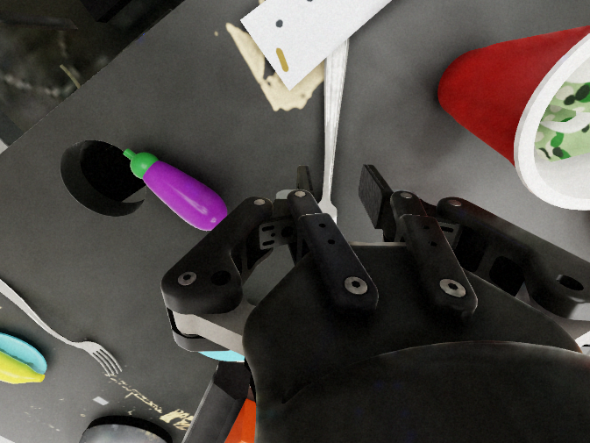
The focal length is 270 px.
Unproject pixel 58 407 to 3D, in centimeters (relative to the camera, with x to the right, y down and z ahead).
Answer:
(-36.0, 27.2, 42.9)

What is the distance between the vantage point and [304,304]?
7.9cm

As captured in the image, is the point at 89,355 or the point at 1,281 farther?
the point at 89,355

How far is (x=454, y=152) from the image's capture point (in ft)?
0.708

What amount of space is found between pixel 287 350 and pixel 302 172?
4.00 inches

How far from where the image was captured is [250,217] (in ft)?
0.358

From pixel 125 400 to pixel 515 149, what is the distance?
534mm

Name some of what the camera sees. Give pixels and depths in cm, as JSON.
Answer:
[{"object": "fork", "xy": [330, 119], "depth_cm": 18.9}, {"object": "purple toy eggplant", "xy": [190, 197], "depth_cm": 19.8}]

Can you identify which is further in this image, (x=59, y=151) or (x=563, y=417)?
(x=59, y=151)

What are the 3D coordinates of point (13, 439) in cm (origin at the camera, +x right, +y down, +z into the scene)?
(-48.5, 36.2, 48.7)

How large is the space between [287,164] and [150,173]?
0.104m

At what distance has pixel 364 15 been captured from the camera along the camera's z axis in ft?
0.479

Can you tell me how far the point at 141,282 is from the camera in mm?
286

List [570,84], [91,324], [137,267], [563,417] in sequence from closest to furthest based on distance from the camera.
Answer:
[563,417] → [570,84] → [137,267] → [91,324]

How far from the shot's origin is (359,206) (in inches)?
9.50

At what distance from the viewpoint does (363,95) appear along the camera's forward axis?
7.38 inches

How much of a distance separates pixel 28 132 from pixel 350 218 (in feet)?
0.893

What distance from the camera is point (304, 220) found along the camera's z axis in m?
0.101
